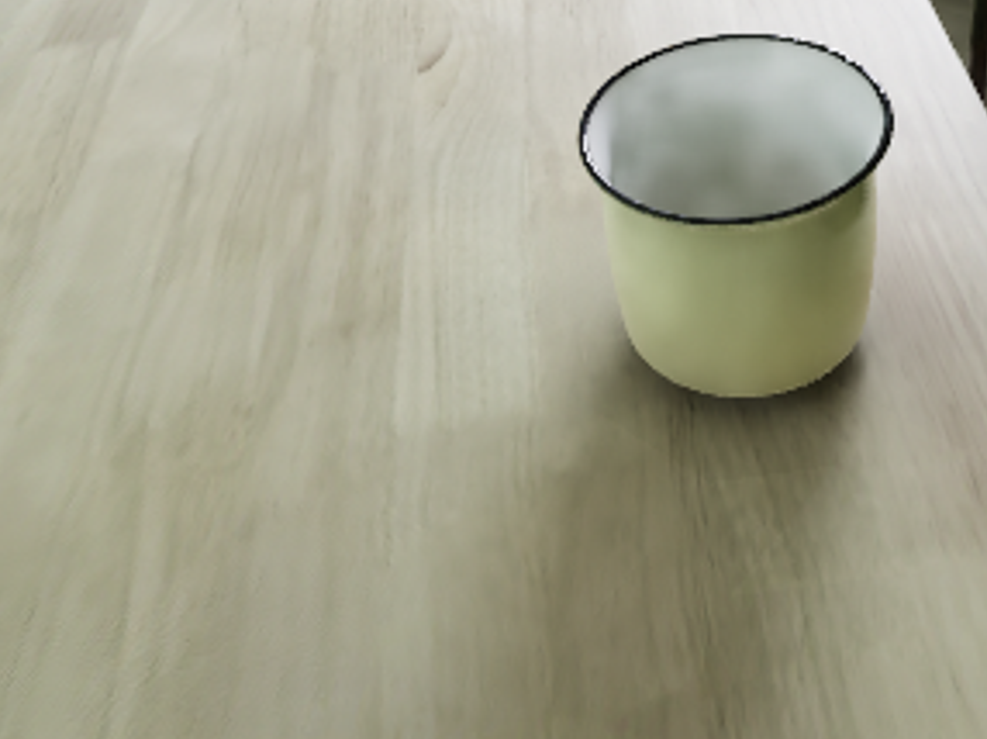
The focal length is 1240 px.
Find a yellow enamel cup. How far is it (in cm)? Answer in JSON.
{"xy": [767, 281], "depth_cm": 36.5}
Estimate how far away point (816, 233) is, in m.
0.360
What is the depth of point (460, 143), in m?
0.534
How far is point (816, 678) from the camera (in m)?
0.333
